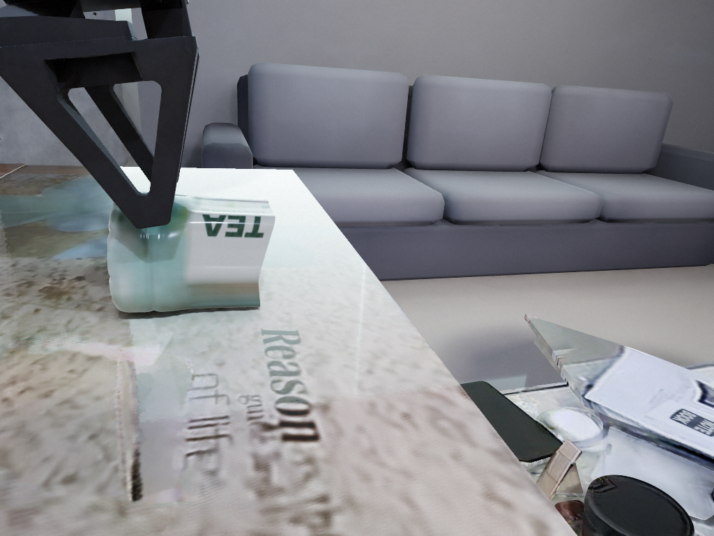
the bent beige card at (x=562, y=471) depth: 20.8 inches
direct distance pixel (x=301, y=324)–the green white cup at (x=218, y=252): 2.3 inches
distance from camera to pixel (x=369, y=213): 83.9 inches
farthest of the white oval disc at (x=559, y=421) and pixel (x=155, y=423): the white oval disc at (x=559, y=421)
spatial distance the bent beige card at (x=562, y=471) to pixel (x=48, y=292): 19.9 inches
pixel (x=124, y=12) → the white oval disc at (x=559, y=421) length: 33.8 inches
